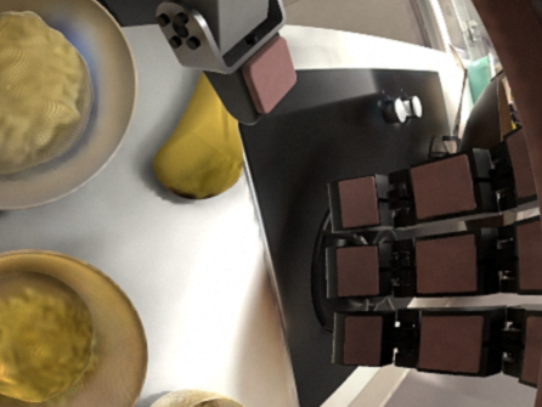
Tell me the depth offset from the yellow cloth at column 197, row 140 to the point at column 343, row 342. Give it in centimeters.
-8.8
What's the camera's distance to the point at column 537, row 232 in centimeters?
9.5
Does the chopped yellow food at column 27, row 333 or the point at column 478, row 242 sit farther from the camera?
chopped yellow food at column 27, row 333
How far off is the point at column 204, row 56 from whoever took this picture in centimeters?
9.0
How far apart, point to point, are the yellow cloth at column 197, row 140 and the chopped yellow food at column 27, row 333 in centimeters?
18.0
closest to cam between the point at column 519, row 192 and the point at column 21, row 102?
point at column 519, row 192
